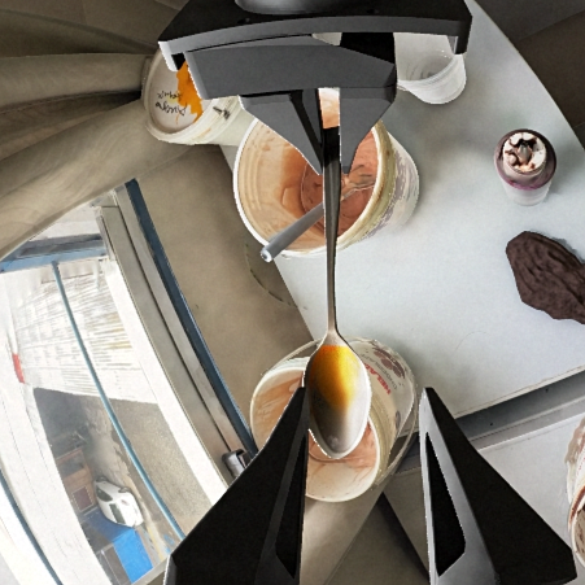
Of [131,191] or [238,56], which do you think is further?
[131,191]

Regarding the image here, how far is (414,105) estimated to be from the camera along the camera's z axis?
0.53 metres

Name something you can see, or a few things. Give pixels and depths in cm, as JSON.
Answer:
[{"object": "metal spoon", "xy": [336, 385], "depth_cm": 20.1}, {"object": "spatula spoon", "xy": [279, 240], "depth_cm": 43.8}]

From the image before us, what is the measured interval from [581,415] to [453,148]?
0.42 meters

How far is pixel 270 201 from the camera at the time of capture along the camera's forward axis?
1.731 feet

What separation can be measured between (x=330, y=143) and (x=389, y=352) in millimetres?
419

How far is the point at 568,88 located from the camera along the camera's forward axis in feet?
3.25

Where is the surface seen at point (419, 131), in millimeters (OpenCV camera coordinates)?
(177, -241, 527)

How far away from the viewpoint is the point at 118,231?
1.839 ft

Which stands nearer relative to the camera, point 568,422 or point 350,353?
point 350,353

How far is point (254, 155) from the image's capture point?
1.607ft

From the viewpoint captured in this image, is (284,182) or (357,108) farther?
(284,182)

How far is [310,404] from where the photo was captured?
201mm

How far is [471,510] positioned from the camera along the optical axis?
6.9 centimetres

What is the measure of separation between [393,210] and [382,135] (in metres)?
0.11

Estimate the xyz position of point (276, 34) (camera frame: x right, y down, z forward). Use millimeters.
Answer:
(-8, -82, 108)

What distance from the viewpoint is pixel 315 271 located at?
0.65 m

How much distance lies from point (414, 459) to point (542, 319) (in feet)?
1.10
